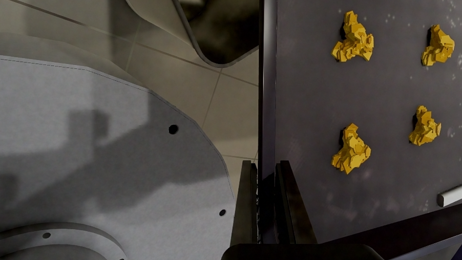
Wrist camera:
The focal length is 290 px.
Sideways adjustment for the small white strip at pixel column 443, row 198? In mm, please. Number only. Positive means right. 137
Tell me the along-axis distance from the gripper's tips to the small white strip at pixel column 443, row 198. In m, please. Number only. 0.057
